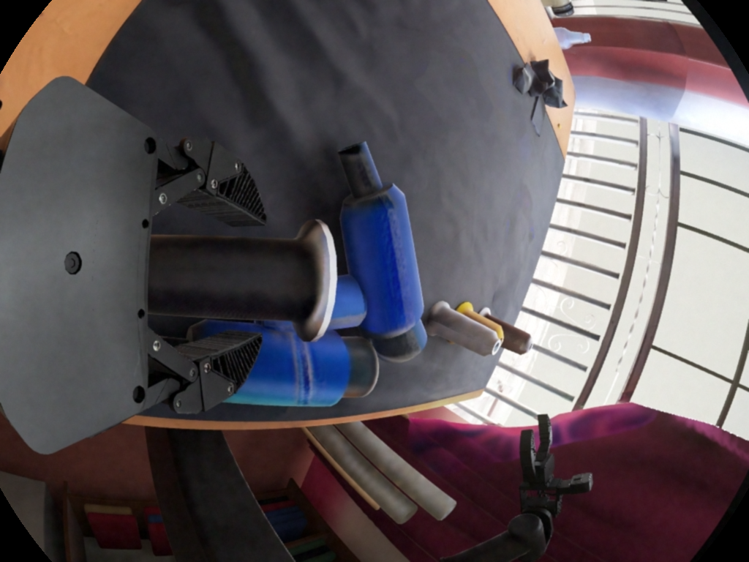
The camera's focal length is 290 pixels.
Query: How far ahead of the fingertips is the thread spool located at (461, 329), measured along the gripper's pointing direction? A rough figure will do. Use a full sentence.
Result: Looking down the gripper's axis, the fingertips are behind the thread spool located at (461, 329) by 24 centimetres.
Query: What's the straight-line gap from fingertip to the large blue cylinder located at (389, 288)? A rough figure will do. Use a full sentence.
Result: The large blue cylinder located at (389, 288) lies roughly 14 centimetres from the fingertips.
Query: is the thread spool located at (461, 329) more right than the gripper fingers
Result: Yes.
